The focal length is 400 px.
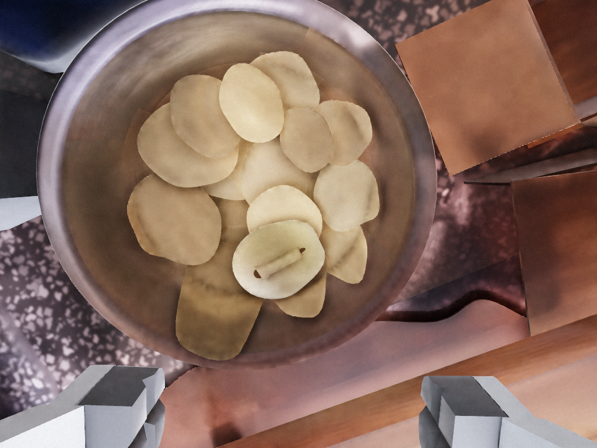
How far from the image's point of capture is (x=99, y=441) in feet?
0.228

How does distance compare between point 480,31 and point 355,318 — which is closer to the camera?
point 355,318

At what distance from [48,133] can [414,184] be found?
24.5 centimetres

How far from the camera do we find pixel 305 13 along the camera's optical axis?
0.240 metres

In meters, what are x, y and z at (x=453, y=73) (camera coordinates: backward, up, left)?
(-0.436, 0.165, -0.171)

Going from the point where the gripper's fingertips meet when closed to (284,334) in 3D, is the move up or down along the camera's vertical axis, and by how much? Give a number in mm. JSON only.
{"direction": "down", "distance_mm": 53}

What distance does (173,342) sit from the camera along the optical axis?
1.005 feet

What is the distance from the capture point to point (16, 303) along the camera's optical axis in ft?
1.990

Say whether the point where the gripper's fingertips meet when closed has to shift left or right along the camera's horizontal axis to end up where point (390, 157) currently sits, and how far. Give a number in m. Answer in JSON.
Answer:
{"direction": "right", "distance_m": 0.073}

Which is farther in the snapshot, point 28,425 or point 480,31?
point 480,31

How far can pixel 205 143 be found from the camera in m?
0.319

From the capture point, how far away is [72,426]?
67 millimetres

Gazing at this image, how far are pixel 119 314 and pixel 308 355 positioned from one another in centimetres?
14.7

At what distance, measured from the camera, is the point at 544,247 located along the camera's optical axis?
1.481 ft

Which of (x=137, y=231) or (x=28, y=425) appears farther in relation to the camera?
(x=137, y=231)

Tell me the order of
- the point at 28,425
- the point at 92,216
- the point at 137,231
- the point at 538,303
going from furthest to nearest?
the point at 538,303 → the point at 137,231 → the point at 92,216 → the point at 28,425

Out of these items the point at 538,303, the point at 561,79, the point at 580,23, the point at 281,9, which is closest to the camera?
the point at 281,9

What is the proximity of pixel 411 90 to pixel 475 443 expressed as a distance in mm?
230

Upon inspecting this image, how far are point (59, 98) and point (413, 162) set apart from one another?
233mm

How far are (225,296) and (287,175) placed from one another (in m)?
0.123

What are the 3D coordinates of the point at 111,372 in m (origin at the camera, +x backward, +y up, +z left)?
(-0.080, -0.030, 0.038)

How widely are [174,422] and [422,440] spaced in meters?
0.626

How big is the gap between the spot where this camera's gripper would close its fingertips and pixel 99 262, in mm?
255

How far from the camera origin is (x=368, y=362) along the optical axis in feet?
1.949

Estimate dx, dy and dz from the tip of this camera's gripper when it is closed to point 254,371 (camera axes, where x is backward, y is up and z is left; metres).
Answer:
(-0.510, -0.184, 0.065)

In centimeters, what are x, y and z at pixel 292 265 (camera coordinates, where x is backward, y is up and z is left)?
(-34.5, -3.6, 0.5)

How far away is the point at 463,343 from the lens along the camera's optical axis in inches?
23.09
